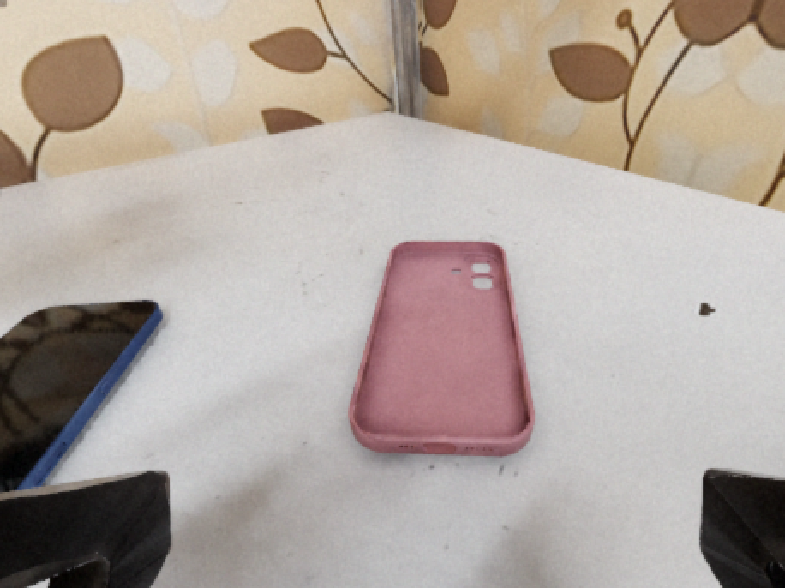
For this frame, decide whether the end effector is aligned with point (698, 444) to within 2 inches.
no

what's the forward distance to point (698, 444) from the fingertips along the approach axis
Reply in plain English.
3.2 inches in the pointing direction.

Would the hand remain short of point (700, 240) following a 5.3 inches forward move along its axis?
yes

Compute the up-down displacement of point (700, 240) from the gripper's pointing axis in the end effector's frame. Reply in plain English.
Around 2.5 inches up, I think.

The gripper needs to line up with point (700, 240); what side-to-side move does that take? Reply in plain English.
Estimate: 7.5 inches to the right.

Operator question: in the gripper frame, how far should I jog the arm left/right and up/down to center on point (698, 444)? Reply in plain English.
The gripper should go 4.1 inches to the right and 1.0 inches down.

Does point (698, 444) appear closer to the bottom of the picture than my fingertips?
No.

